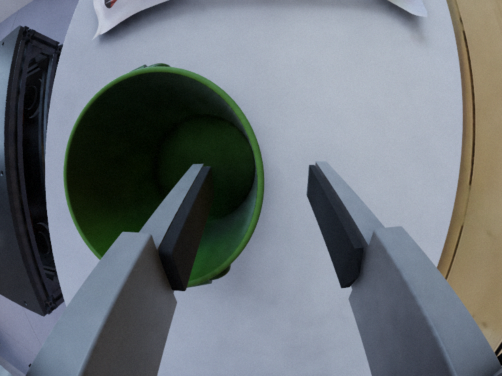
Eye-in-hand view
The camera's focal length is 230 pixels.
Query: The point at (240, 44) closer than 30 centimetres to the fingertips?
Result: Yes.
Query: What direction, left or right, puts the gripper in line with the point at (429, 125)?
Result: Right.
Query: Tell me how to nudge the arm so it's aiming right at the point at (357, 4). [centimetres]
Result: Right 8 centimetres and up 11 centimetres.
Query: How far forward along the gripper's axis does the point at (429, 125) sit relative to the gripper's fingertips? [centimetres]
Result: 8 centimetres.
Query: Tell me the along-axis distance from the gripper's tips to the point at (357, 4). [centimetres]
Result: 12 centimetres.
